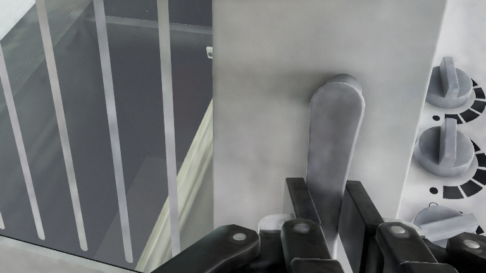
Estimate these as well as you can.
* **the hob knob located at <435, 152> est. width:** 4.2cm
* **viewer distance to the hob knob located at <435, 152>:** 32.6cm
